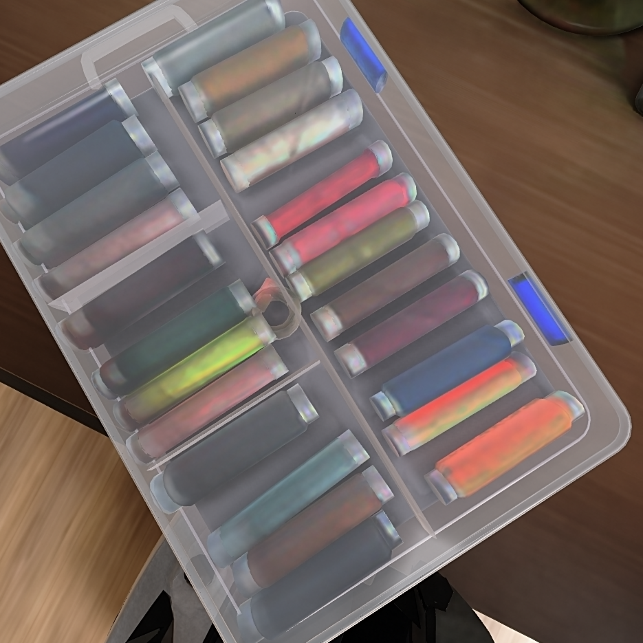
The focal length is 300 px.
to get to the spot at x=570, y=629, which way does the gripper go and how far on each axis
13.8 cm to the right, 2.3 cm down and 1.4 cm forward in the hand's frame.
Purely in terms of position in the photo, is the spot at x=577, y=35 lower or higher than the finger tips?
The spot at x=577, y=35 is higher in the photo.
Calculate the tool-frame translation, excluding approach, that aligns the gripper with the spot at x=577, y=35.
Aligning the claw with the spot at x=577, y=35 in the gripper's frame takes 16.1 cm to the right and 29.2 cm up.
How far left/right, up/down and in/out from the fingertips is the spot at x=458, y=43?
Estimate: 9.4 cm to the right, 28.7 cm up and 1.2 cm forward.
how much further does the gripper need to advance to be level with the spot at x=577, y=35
Still 1.2 cm.
